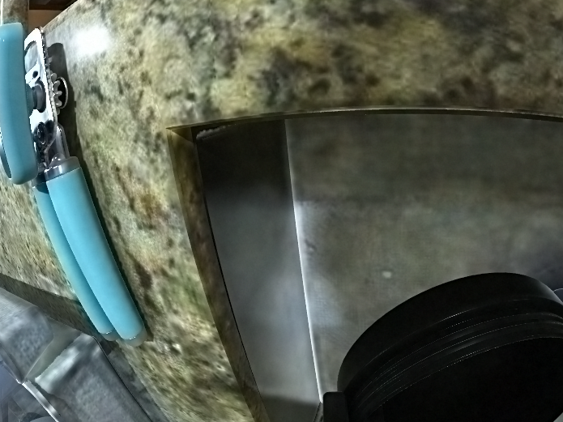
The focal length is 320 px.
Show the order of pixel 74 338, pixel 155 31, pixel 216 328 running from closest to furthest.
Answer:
pixel 155 31 < pixel 216 328 < pixel 74 338

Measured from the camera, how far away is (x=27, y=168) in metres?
0.13

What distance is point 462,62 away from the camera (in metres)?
0.09

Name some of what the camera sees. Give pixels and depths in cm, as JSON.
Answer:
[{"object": "black round lid", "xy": [479, 398], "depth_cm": 10.2}, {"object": "clear dish rack", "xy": [118, 421], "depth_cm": 20.3}]

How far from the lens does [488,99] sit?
86 millimetres

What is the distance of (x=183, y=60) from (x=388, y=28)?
0.08 m

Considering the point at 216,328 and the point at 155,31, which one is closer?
the point at 155,31

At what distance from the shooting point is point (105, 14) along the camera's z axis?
4.96 inches

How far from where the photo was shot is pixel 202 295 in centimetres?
16.6

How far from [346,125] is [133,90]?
175 millimetres

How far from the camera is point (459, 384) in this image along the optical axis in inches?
3.89

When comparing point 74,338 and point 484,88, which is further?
point 74,338

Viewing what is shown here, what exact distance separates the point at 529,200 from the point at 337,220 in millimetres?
180

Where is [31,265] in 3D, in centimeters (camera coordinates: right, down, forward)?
(-26.3, 5.2, 25.8)

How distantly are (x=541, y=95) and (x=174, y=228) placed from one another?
0.554ft

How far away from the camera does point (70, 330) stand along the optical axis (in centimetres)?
21.6

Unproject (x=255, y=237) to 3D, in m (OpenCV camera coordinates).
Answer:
(-0.018, 0.018, 0.221)

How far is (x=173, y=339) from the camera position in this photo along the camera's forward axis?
0.642ft
